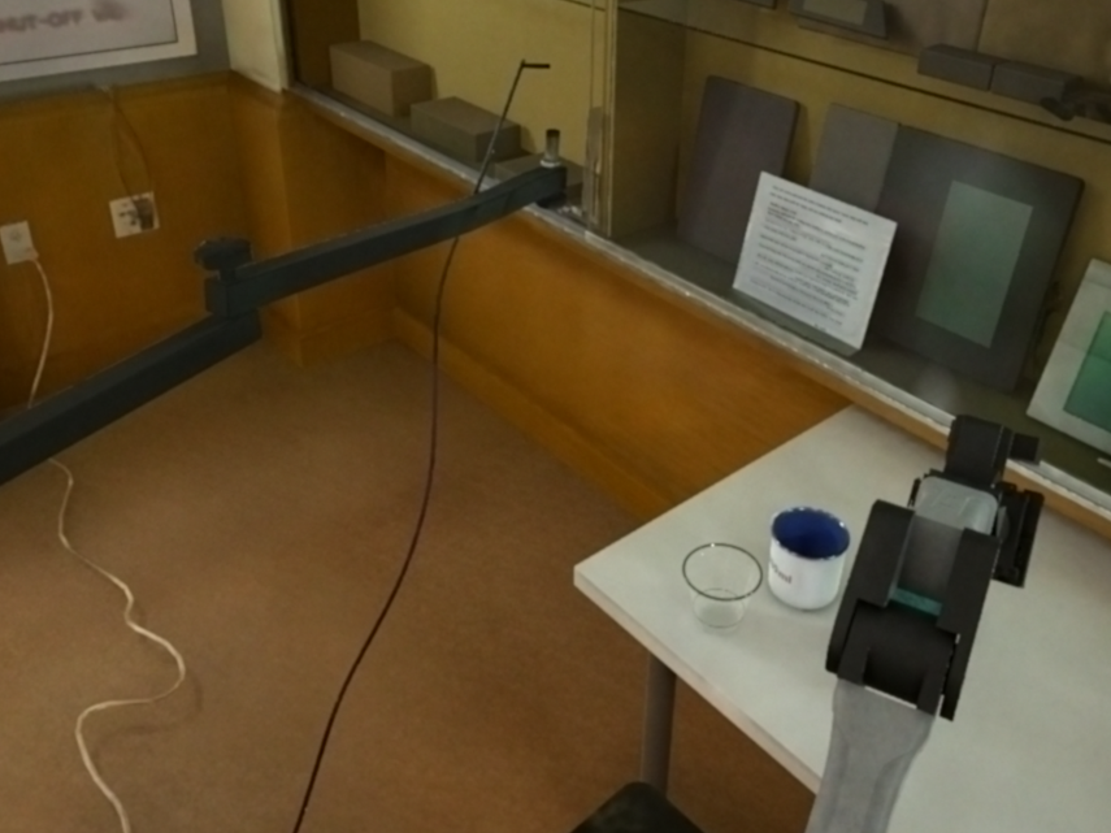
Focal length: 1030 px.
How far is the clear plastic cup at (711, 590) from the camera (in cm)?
122.6
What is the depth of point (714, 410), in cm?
228.5
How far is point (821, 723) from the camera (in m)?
1.13
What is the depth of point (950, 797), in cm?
105.6
